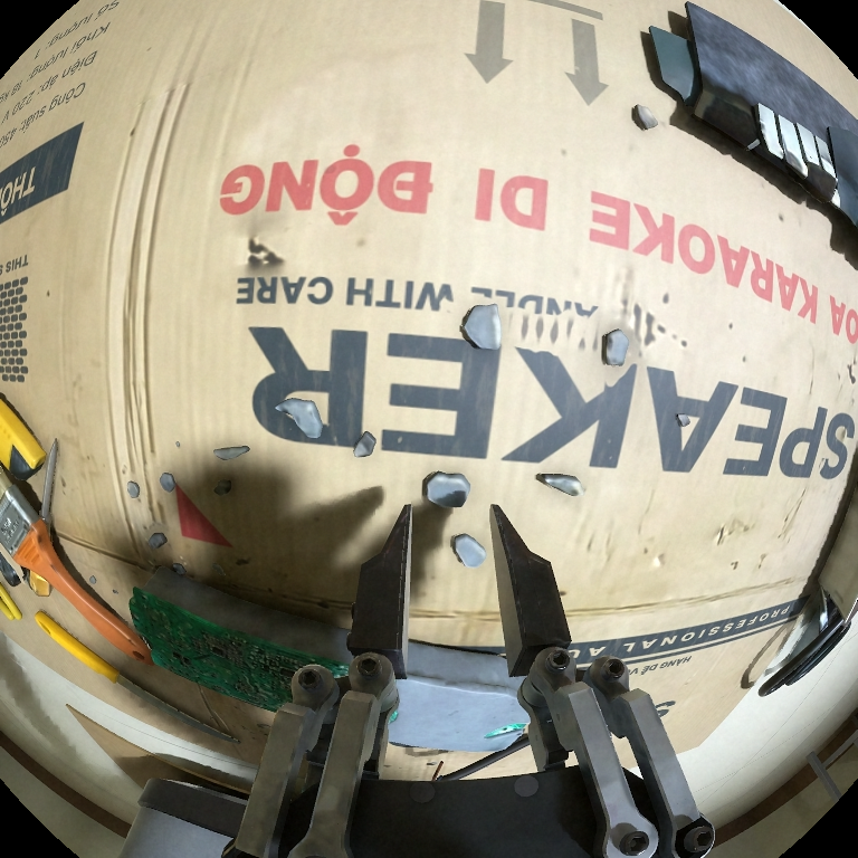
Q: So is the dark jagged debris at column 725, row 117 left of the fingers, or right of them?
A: Right
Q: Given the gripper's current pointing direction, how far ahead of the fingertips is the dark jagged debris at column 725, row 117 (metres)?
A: Approximately 0.057 m
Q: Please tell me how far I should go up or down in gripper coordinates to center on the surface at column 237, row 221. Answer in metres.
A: Up by 0.101 m
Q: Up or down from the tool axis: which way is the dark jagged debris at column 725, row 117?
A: Up
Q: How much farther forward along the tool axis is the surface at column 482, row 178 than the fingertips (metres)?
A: Approximately 0.057 m
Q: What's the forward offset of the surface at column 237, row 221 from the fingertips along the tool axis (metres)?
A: Approximately 0.053 m
